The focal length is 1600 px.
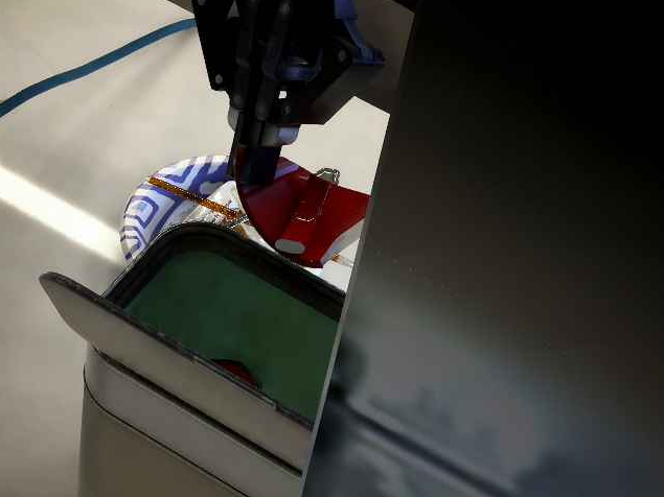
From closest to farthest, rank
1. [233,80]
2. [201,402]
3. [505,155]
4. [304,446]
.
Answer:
[505,155] < [304,446] < [201,402] < [233,80]

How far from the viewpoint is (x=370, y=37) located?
103.89 inches

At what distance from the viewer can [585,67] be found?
0.367 metres

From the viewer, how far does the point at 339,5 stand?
0.841 metres

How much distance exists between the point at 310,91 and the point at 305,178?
0.085 meters

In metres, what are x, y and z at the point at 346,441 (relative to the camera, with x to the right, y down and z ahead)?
(0.005, 0.063, 0.520)

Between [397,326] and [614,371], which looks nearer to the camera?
[614,371]

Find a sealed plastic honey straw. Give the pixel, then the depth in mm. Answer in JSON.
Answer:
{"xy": [223, 211], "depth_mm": 1175}

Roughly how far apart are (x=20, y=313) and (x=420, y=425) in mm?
694

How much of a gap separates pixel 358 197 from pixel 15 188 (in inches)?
15.02

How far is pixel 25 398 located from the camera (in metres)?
1.097

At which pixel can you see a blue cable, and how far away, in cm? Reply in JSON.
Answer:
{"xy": [7, 104], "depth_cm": 110.1}

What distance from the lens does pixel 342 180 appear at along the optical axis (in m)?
1.265

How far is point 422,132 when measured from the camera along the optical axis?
0.408m

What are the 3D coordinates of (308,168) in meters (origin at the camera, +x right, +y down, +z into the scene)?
(-0.018, -0.063, 1.268)

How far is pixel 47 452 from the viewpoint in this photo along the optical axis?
3.521 feet

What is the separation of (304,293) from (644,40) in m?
0.585

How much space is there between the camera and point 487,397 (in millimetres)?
467

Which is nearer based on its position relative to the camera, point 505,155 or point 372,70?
point 505,155
